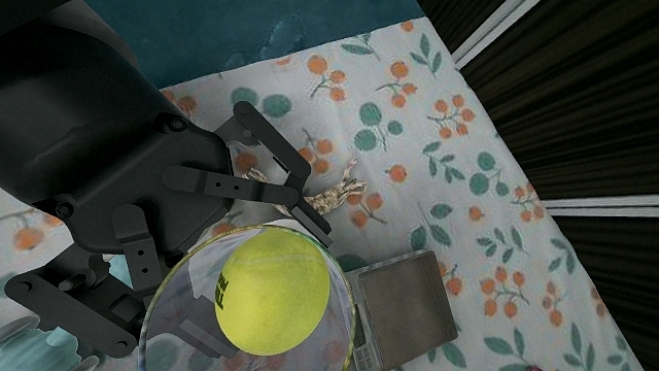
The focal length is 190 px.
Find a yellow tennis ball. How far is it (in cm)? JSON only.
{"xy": [273, 276], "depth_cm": 9.4}
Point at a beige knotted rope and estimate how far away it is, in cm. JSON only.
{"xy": [315, 201], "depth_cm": 22.4}
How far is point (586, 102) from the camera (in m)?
0.432
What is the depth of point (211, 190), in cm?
10.2
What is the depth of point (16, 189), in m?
0.072
